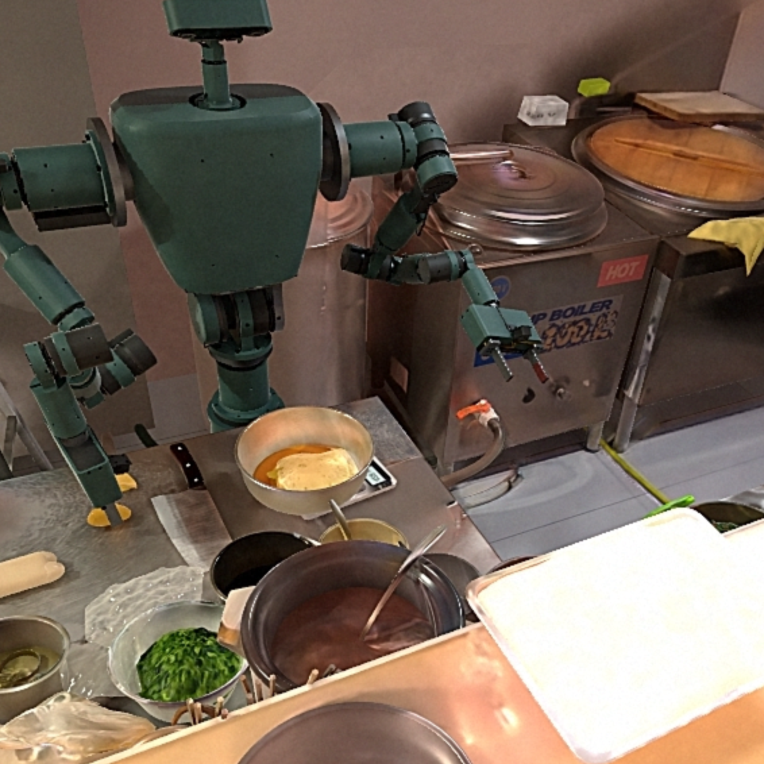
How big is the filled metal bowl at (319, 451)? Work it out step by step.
Physical size ≈ 22.0 cm
Edge pixels: (236, 460), (372, 460)
Size in pixels = 372 - 236 = 136 px
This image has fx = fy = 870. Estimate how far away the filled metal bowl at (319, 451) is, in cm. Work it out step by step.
Depth = focal length × physical size / size in pixels = 870 × 22.0 / 136 = 140.7 cm
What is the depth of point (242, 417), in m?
1.79
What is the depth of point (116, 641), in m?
1.13
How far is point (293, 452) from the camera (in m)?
1.50
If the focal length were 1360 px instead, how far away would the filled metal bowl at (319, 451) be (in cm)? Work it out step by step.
Depth = focal length × physical size / size in pixels = 1360 × 22.0 / 136 = 220.0 cm
